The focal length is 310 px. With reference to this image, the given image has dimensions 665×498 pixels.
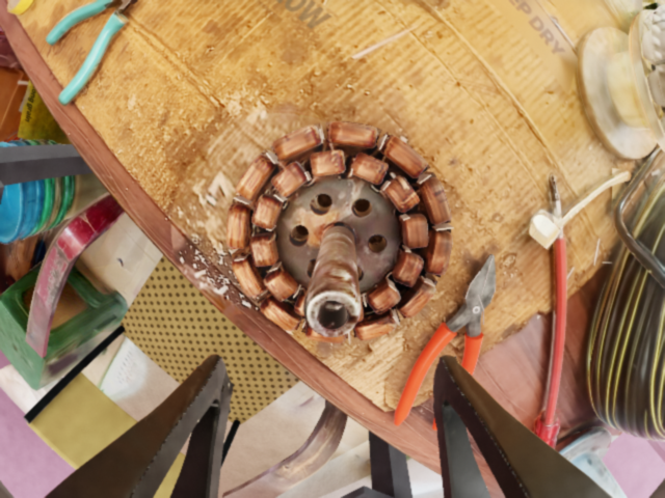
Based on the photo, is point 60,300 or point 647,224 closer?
point 647,224

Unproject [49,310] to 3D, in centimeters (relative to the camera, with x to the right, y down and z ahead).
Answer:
(-47.3, 10.3, 36.9)

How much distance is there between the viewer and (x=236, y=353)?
76.6 cm

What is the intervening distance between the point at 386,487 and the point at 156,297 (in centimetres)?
69.3

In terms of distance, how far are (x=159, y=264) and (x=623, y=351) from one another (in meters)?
0.875

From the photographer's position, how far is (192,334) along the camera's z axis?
75.8 cm

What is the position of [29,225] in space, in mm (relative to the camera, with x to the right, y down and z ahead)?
(-810, -62, 563)

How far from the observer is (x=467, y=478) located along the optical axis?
0.071m

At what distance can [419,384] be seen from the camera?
23.9 centimetres

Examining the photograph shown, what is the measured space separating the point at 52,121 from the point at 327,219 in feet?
4.128

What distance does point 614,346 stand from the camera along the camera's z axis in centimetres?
20.0

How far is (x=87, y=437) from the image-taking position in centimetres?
48.0

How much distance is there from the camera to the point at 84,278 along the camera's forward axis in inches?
41.55

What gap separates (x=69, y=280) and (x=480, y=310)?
1.434 m

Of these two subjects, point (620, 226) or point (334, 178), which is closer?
point (334, 178)

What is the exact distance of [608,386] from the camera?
20.8 centimetres

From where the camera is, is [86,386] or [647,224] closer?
[647,224]

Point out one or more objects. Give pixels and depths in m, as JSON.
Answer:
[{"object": "long red screwdriver", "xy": [544, 425], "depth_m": 0.246}, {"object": "teal long nose pliers", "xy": [113, 25], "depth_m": 0.169}, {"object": "copper wound motor stator", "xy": [283, 267], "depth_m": 0.180}, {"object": "orange handled wire cutters", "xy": [477, 283], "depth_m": 0.214}, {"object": "small cream block", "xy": [550, 232], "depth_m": 0.198}]
